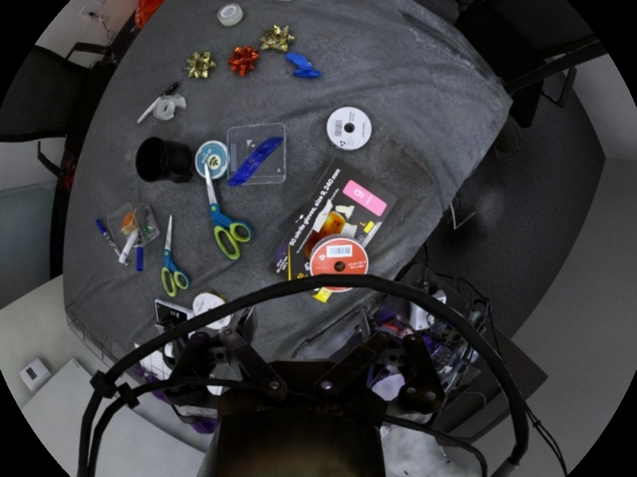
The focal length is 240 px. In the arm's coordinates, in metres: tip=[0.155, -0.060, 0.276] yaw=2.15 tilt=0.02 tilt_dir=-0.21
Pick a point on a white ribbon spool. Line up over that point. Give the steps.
White ribbon spool: at (354, 117)
Going straight down, the gripper lands at: (315, 240)
Error right in the image ≈ 0.070 m
Error up in the image ≈ 0.226 m
Image right, in the arm's axes = (cos(yaw), sin(yaw)) = (cos(2.15), sin(2.15)) = (-0.547, 0.837)
Image up, in the arm's axes = (-sin(yaw), cos(yaw)) = (-0.837, -0.547)
Move = error right × image right + error up × image up = 0.070 × (-0.547, 0.837) + 0.226 × (-0.837, -0.547) = (-0.227, -0.065) m
New position = tip + move = (0.155, -0.060) + (-0.227, -0.065) = (-0.072, -0.125) m
Length of the move = √((-0.227)² + (-0.065)²) = 0.236 m
Already lined up (within 0.02 m)? 0.236 ≥ 0.02, so no
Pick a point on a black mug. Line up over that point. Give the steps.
Black mug: at (172, 164)
Going straight down, the gripper lands at: (315, 240)
Error right in the image ≈ -0.256 m
Error up in the image ≈ 0.146 m
Image right, in the arm's axes = (cos(yaw), sin(yaw)) = (cos(2.15), sin(2.15)) = (-0.547, 0.837)
Image up, in the arm's axes = (-sin(yaw), cos(yaw)) = (-0.837, -0.547)
Move = error right × image right + error up × image up = -0.256 × (-0.547, 0.837) + 0.146 × (-0.837, -0.547) = (0.018, -0.294) m
New position = tip + move = (0.155, -0.060) + (0.018, -0.294) = (0.173, -0.354) m
Length of the move = √(0.018² + (-0.294)²) = 0.295 m
Already lined up (within 0.02 m)? 0.295 ≥ 0.02, so no
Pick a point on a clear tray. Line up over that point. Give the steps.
Clear tray: at (143, 225)
Going straight down, the gripper lands at: (315, 240)
Error right in the image ≈ -0.371 m
Error up in the image ≈ 0.031 m
Image right, in the arm's axes = (cos(yaw), sin(yaw)) = (cos(2.15), sin(2.15)) = (-0.547, 0.837)
Image up, in the arm's axes = (-sin(yaw), cos(yaw)) = (-0.837, -0.547)
Move = error right × image right + error up × image up = -0.371 × (-0.547, 0.837) + 0.031 × (-0.837, -0.547) = (0.177, -0.327) m
New position = tip + move = (0.155, -0.060) + (0.177, -0.327) = (0.332, -0.387) m
Length of the move = √(0.177² + (-0.327)²) = 0.372 m
Already lined up (within 0.02 m)? 0.372 ≥ 0.02, so no
